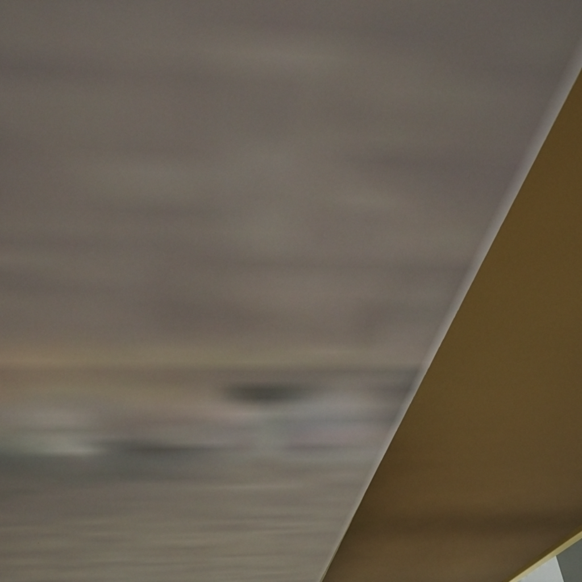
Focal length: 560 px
The distance between the lens and pixel (418, 348) is 30.8 cm.
The photo places pixel (194, 176) at a depth of 21.2 cm.
Between pixel (317, 404) and pixel (260, 291), the distance is 11.4 cm.
The distance between the lens and pixel (317, 404) is 34.8 cm.
